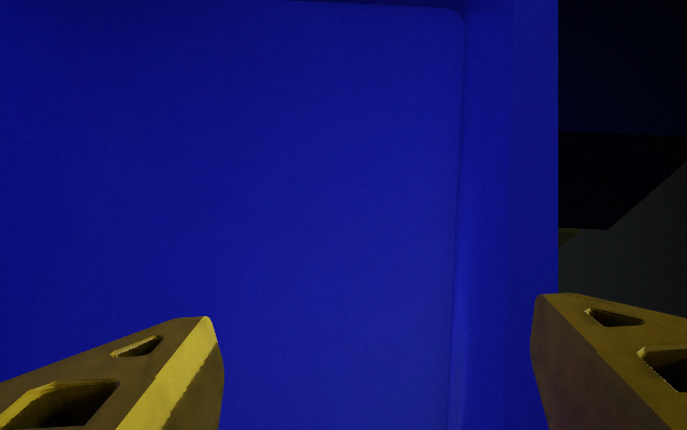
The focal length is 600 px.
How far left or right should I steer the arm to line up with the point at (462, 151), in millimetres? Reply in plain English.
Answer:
Taken left-right from the claw, the point at (462, 151) is located 69 millimetres to the right.
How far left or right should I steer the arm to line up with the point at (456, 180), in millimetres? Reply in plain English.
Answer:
Taken left-right from the claw, the point at (456, 180) is located 69 millimetres to the right.
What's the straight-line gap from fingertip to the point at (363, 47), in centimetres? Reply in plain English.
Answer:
Distance from the claw tips to the point at (363, 47) is estimated at 36.1 centimetres.
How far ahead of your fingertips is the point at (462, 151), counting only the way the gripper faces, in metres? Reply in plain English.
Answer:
The fingertips would come level with the point at (462, 151) after a forward move of 0.260 metres.
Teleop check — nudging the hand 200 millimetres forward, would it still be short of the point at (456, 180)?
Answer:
yes
